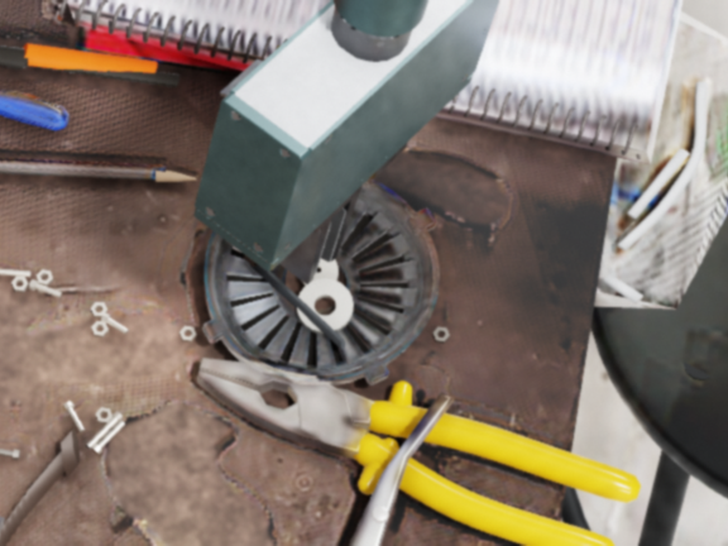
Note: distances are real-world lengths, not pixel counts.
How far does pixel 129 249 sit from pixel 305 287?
0.09 m

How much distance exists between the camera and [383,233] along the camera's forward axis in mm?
1765

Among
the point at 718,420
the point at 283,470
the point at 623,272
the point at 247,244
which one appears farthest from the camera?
the point at 718,420

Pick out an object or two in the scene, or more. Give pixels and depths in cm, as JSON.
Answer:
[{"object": "ballpoint pen", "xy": [72, 169], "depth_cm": 177.4}, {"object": "yellow handled pliers", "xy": [326, 410], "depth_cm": 172.0}, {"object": "silver locking pliers", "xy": [379, 501], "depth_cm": 169.0}, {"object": "blue handled screwdriver", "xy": [32, 115], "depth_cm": 178.2}]

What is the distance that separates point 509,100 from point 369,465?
0.19 metres

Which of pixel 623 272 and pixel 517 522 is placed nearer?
pixel 517 522

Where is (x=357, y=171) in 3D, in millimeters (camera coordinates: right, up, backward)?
(-3, 44, -1626)

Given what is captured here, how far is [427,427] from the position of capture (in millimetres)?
1699

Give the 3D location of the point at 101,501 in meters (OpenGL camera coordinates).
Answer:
(-0.120, -0.105, -1.714)

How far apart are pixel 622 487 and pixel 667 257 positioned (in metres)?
0.20

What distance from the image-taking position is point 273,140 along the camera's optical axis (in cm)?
154.9

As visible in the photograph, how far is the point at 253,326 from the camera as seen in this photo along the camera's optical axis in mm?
1742

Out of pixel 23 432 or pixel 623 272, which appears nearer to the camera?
pixel 23 432

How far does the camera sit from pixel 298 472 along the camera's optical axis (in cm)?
172.3

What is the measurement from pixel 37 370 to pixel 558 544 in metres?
0.26

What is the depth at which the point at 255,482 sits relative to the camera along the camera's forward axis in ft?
5.64

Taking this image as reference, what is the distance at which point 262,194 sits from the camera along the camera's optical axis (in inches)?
62.11

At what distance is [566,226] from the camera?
1776 mm
